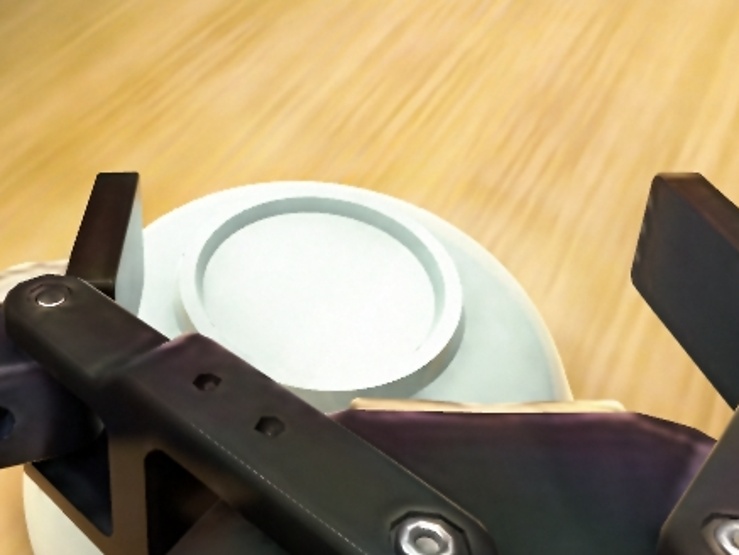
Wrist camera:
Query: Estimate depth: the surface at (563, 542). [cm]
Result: 9.0 centimetres
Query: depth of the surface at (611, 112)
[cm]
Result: 34.7 centimetres
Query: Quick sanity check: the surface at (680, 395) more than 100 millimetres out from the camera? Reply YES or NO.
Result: YES
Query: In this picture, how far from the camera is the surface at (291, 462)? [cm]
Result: 8.5 centimetres
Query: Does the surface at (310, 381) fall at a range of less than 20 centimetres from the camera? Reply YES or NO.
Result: YES
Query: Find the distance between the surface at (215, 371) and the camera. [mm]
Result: 94 millimetres
